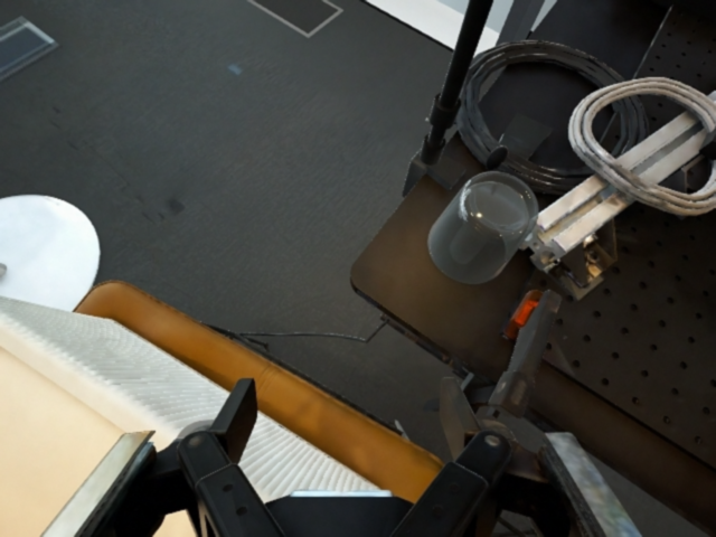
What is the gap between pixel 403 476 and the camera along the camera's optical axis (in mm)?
338

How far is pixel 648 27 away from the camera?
0.47 metres

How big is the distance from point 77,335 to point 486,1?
375 mm

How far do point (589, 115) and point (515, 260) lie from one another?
0.504 feet

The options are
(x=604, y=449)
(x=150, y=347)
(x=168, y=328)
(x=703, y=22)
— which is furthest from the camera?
(x=703, y=22)

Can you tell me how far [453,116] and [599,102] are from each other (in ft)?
0.53

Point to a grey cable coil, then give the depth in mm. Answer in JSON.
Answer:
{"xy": [613, 175], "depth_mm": 298}

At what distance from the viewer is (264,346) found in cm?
107.2

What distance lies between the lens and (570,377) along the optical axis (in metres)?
0.29

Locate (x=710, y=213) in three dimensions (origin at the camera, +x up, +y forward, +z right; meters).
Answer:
(0.055, 0.351, 0.353)

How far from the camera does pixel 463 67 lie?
25.8 cm

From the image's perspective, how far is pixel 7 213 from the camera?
1.22 metres

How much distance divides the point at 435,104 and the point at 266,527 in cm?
30.3

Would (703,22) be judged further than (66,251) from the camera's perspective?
No

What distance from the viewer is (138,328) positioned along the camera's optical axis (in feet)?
1.30

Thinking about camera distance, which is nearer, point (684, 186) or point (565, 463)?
point (565, 463)

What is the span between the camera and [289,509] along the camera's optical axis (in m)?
0.10

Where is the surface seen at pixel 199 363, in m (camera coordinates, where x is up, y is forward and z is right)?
(-0.106, 0.393, -0.177)

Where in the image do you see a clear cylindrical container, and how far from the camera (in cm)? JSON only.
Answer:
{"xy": [486, 246], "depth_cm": 26.7}
